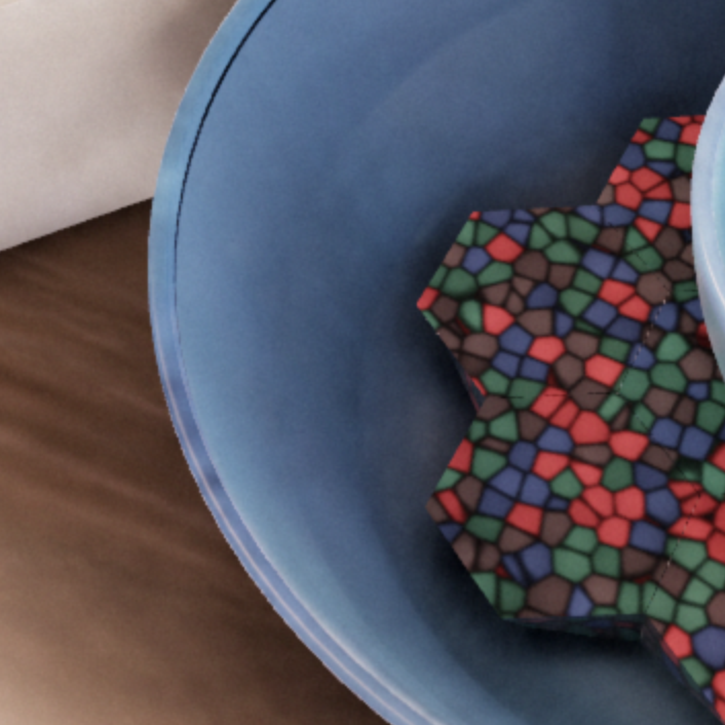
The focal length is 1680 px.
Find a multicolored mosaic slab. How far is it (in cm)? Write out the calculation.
Pixel: (580, 530)
Endpoints: (451, 461), (673, 552)
Size in pixels = √((673 - 451)² + (552 - 461)²) = 240 px
Real size ≈ 3.6 cm
Distance from the camera = focal length · real size / size in pixels = 1680 · 3.6 / 240 = 25.2 cm
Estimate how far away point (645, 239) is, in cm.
28.1
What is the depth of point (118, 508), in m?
0.277
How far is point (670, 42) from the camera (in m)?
0.300
